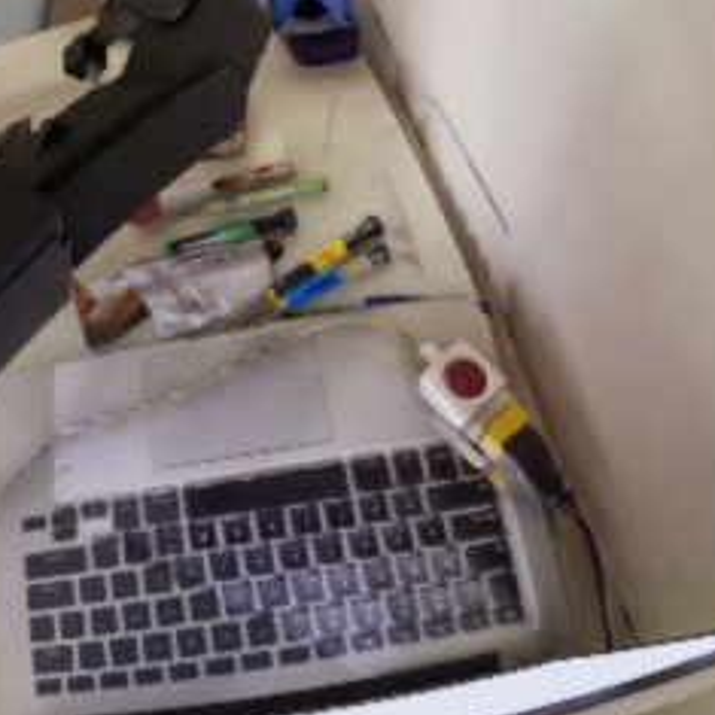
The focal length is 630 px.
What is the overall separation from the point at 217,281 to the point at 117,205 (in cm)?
11.8

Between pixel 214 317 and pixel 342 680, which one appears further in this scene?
pixel 214 317

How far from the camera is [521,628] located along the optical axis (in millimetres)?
309

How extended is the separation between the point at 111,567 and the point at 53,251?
174 mm

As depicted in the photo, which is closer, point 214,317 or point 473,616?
point 473,616

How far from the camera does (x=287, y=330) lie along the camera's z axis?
38.8 centimetres

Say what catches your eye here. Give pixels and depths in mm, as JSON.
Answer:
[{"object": "silver laptop", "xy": [263, 497], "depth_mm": 336}, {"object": "white charging cable", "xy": [430, 348], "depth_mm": 365}, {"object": "black cable connector", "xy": [533, 460], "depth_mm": 334}, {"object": "white cloth", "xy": [187, 293], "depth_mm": 413}, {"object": "brown printed card", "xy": [135, 311], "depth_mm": 409}]

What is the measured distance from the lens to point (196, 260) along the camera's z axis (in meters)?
0.421

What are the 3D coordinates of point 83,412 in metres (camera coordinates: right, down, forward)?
(-0.166, 0.030, 0.355)

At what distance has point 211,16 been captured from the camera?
0.323 m

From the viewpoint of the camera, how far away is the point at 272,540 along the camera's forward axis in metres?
0.324

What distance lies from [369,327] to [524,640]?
207 mm

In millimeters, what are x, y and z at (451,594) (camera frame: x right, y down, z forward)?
(53, 125, 316)

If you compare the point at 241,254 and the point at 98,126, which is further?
the point at 241,254

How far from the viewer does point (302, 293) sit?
40.9 cm

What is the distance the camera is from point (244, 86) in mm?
357

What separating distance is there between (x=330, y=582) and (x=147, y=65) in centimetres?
31.8

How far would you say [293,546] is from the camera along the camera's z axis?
32.3 cm
